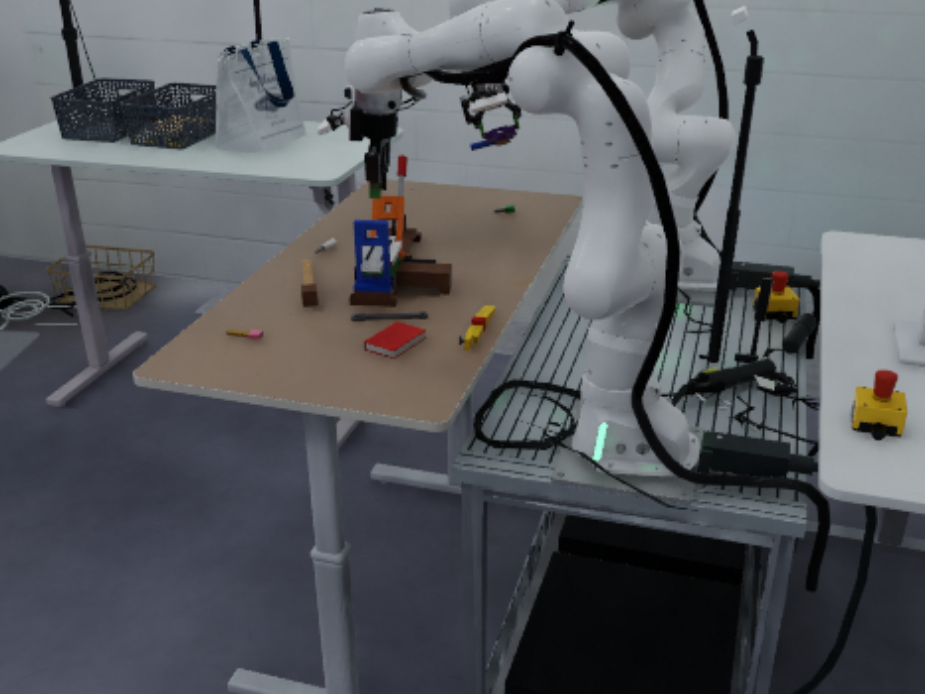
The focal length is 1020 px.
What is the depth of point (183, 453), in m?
3.288
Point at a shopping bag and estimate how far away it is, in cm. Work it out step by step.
Position in the image: (248, 114)
Opposite edges: (244, 43), (263, 150)
Span in pixels = √((263 - 244)² + (150 - 43)²) = 109 px
Real span ≈ 30.7 cm
Distance from the camera = focal length × real span / span in pixels = 1020 × 30.7 / 109 = 287.3 cm
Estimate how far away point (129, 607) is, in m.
2.641
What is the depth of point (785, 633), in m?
2.528
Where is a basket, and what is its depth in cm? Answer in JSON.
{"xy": [141, 110], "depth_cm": 318.0}
